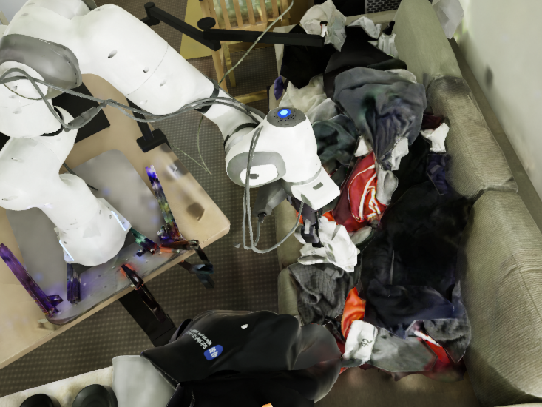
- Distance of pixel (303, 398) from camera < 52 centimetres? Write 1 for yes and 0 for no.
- 0
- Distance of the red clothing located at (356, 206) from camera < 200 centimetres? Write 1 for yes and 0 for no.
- 1
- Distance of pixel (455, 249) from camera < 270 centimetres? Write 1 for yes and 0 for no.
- 1
